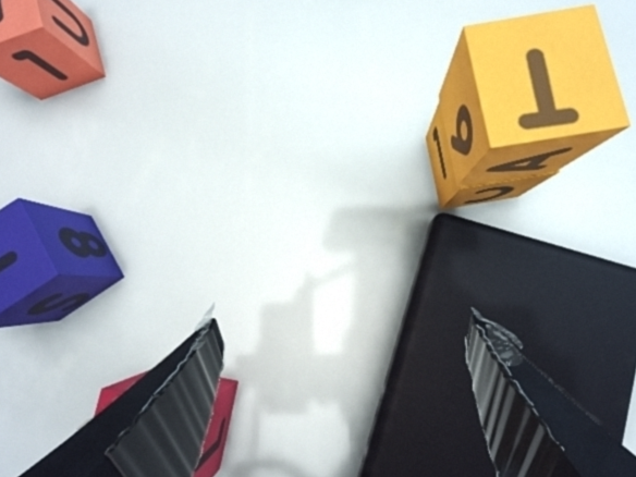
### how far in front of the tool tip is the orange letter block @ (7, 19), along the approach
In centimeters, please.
16.1 centimeters

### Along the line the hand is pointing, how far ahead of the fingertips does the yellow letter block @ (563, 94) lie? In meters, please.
0.059 meters

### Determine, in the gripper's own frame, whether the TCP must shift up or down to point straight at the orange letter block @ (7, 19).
up

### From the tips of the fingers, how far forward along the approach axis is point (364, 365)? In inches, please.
2.5 inches

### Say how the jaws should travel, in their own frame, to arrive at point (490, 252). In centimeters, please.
7.8 centimeters right / 2.8 centimeters down / 8.4 centimeters forward

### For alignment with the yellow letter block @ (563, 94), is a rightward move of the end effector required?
yes

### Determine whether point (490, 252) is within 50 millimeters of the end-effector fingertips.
no

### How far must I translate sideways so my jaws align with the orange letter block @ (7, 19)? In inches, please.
7.8 inches left

